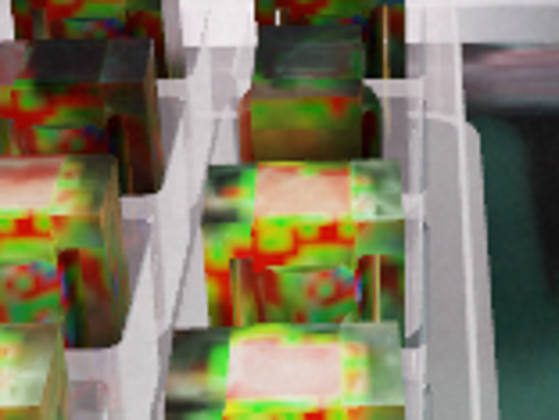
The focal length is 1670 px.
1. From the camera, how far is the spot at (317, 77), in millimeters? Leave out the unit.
306
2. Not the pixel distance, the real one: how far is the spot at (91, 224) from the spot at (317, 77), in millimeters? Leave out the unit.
59
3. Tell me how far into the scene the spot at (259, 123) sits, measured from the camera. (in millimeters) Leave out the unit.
302
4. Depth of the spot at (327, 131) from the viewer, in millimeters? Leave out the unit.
302
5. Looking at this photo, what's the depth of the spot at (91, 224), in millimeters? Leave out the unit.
268
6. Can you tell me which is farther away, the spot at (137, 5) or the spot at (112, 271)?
spot at (137, 5)
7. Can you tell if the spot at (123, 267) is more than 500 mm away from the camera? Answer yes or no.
No.
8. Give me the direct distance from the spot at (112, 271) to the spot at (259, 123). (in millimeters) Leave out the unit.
42
